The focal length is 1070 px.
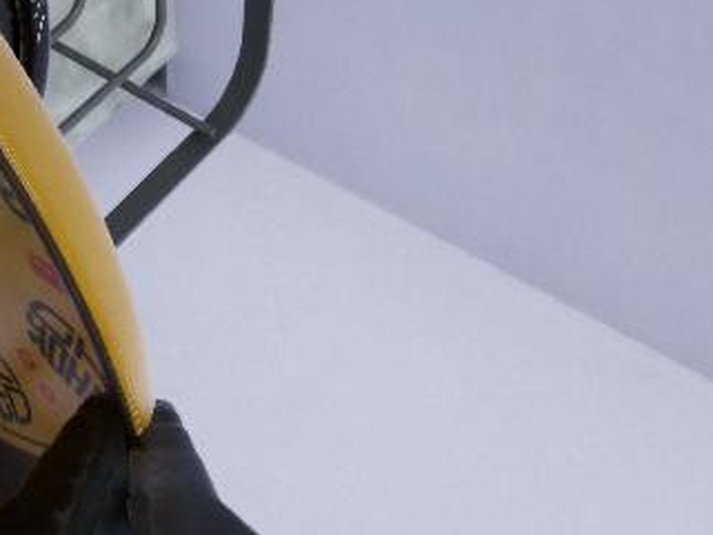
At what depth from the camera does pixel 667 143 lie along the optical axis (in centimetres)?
42.4

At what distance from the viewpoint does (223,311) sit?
50.1 centimetres

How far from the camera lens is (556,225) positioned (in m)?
0.480

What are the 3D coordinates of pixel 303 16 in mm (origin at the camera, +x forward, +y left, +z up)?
(477, 24, 106)

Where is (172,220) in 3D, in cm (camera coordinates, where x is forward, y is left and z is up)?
(52.9, 9.1, 2.3)

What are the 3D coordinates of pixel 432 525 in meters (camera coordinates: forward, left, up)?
(0.445, -0.031, -0.107)

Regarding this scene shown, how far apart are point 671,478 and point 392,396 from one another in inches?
4.74

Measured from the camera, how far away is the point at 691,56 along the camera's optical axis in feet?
1.298

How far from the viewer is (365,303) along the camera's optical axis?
0.506 meters

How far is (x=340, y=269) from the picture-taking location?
1.691ft

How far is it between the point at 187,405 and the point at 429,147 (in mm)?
156

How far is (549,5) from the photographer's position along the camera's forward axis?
411 mm

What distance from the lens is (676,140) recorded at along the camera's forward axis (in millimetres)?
421

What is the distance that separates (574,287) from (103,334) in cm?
40.6

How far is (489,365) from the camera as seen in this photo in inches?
19.30

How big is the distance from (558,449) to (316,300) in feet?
0.418
